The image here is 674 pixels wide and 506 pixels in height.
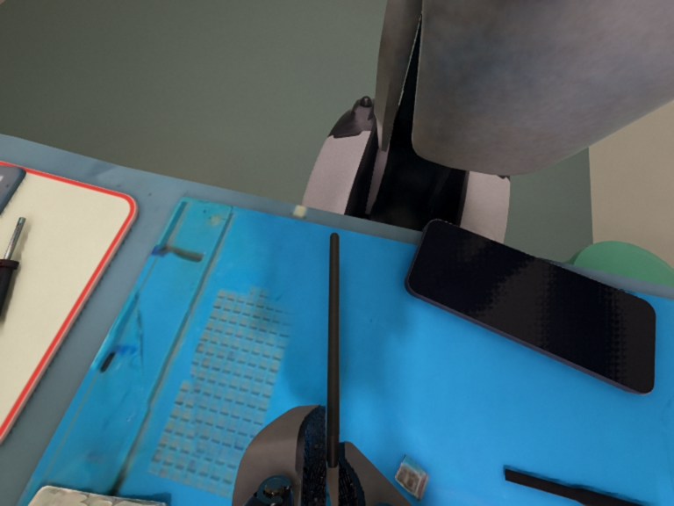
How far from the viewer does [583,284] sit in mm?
180

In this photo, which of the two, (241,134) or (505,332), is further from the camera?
(241,134)

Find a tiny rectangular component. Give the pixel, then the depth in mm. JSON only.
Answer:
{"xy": [417, 481], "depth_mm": 147}

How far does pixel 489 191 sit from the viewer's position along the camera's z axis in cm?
67.7

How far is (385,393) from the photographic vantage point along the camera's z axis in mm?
164

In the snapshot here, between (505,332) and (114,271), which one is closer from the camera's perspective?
(505,332)

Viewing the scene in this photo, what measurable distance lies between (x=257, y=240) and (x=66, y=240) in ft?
0.541

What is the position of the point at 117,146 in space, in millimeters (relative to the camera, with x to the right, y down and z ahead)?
(-1114, -540, 1196)

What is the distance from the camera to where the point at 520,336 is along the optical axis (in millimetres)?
168

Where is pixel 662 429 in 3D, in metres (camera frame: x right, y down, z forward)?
(0.216, 0.117, 0.157)

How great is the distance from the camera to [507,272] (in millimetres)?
183

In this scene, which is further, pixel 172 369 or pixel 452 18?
pixel 172 369

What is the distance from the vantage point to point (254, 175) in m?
1.132

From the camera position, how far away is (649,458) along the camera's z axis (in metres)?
0.152

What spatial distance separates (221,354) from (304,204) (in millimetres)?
571

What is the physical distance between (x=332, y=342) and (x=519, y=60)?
19.2cm

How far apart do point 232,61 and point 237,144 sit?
63.1 centimetres

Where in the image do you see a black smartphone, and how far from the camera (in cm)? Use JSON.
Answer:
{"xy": [590, 336], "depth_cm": 16.8}

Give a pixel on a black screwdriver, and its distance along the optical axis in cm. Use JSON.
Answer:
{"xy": [6, 263], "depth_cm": 18.7}

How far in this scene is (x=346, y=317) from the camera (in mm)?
182
